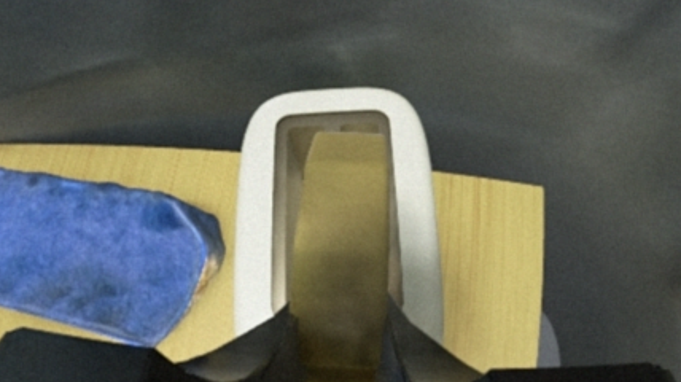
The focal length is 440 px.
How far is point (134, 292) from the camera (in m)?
0.44
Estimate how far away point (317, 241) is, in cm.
11.4
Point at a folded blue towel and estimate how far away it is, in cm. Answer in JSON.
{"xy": [38, 239], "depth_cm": 44.4}
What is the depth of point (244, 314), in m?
0.28
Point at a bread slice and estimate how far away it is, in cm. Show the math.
Location: (344, 247)
Edge pixels: (291, 274), (388, 277)
Size in pixels = sqrt((388 - 291)^2 + (277 - 274)^2) = 97 px
True size ≈ 2.5 cm
Depth = focal length * true size / size in pixels = 440 * 2.5 / 97 = 11.3 cm
